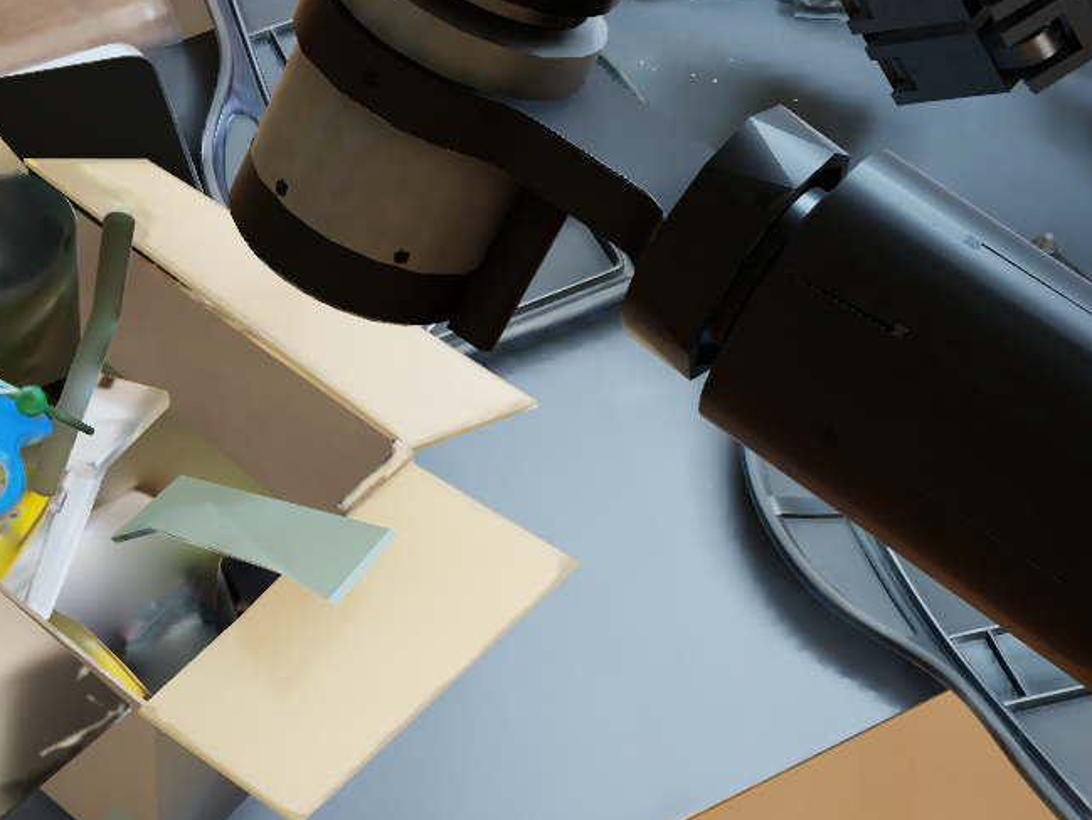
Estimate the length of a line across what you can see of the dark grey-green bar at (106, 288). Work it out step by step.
Physical size ≈ 7.2 cm
Edges: (74, 417), (125, 212)
Size in pixels = √((125 − 74)² + (417 − 212)²) = 211 px
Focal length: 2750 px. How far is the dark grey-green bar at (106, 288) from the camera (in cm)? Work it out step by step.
Depth = focal length × physical size / size in pixels = 2750 × 7.2 / 211 = 93.8 cm
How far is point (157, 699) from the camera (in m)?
0.820
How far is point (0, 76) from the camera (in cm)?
112.1
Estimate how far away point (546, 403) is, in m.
1.041
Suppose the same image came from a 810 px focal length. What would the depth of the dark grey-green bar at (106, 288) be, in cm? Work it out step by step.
Depth = focal length × physical size / size in pixels = 810 × 7.2 / 211 = 27.6 cm
